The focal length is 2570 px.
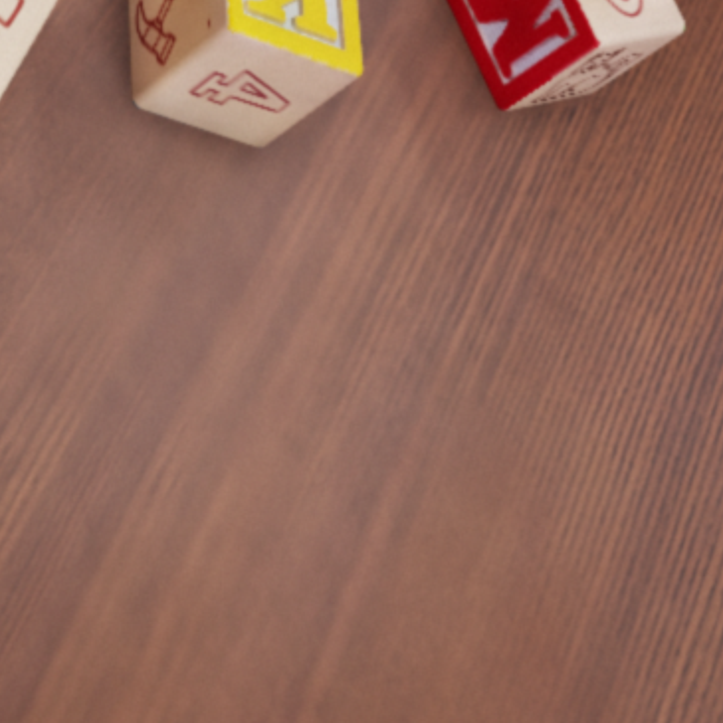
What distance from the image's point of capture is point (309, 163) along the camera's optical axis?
1.584 feet

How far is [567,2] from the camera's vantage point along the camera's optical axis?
0.506m

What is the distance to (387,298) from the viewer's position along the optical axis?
0.482 m

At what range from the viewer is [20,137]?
44.0cm

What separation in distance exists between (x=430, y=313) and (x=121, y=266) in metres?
0.071

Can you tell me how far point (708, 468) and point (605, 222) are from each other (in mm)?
55

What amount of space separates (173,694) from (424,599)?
0.201ft

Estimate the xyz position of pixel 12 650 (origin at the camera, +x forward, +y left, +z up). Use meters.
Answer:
(0.398, 0.054, -0.045)

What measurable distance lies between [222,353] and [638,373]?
0.349 feet

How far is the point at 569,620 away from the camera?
479mm

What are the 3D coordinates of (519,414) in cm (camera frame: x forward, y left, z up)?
(49.3, -3.0, -1.0)

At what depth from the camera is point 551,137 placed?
0.532 m

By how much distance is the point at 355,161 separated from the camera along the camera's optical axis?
1.611 ft

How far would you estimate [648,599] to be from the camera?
19.51 inches

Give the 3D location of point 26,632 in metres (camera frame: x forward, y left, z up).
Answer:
(0.401, 0.052, -0.042)

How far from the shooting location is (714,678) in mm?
499

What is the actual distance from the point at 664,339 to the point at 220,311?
0.115m
